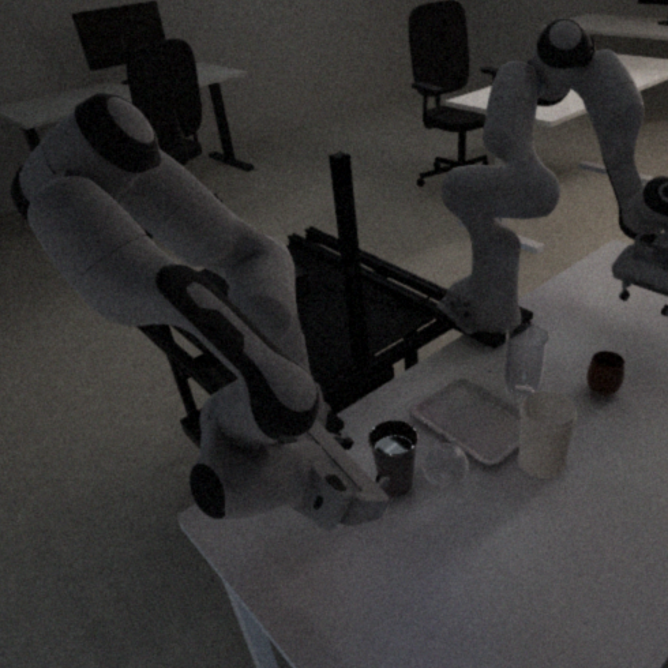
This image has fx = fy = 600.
The distance from the camera to the brown cup located at (601,385) is 50 inches.
In this image, the depth of the clear container located at (529,363) is roughly 48 inches.
Edge to edge, the plastic cup located at (540,443) spans 4 inches.
The physical width of the clear dome comes out to 3 inches.
Between the plastic cup located at (540,443) and the white tray located at (481,421), the distance is 8 inches.
